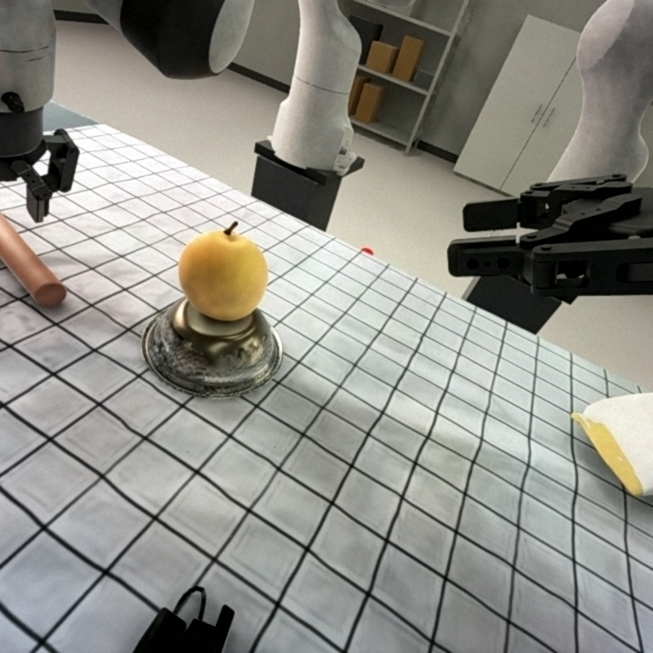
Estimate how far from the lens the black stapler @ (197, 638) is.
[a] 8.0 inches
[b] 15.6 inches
[a]
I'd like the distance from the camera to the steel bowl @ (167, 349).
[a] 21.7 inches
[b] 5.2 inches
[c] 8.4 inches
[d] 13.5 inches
[d]
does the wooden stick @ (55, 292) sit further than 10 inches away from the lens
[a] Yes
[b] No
[a]
